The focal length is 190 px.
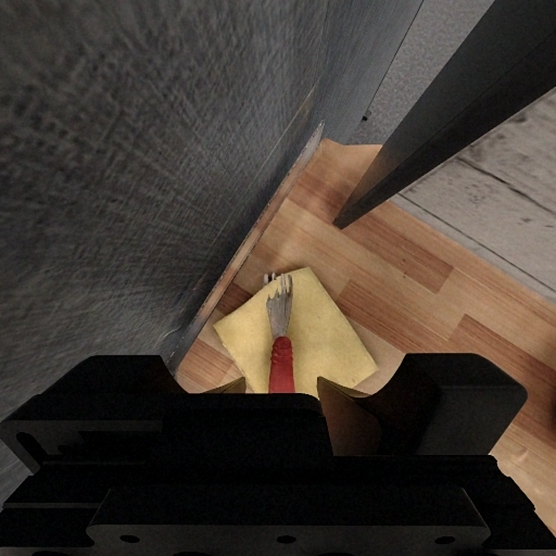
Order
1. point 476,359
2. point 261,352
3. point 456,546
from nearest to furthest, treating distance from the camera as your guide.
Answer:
point 456,546, point 476,359, point 261,352

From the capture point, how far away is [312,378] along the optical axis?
0.171 m

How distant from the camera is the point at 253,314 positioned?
0.557ft

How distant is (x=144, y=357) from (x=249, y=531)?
40 millimetres

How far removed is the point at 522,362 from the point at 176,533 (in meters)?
0.282

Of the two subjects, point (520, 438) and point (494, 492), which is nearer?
point (494, 492)

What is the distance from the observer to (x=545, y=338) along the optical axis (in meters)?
0.173

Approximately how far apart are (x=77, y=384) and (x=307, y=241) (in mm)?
163

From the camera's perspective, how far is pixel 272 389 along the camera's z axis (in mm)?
157

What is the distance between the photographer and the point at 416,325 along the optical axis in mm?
175

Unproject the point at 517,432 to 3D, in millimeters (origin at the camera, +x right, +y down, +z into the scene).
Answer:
(217, 140, 173)

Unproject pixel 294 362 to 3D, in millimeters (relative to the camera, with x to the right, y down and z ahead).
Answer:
(15, 75, 171)

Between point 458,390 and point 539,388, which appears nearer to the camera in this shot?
point 458,390

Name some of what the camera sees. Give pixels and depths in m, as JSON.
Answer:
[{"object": "fork", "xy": [278, 310], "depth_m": 0.167}]

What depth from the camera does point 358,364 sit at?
0.167m

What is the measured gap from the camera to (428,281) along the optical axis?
6.87 inches

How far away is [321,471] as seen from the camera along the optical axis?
0.092 ft

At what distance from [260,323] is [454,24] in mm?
1429
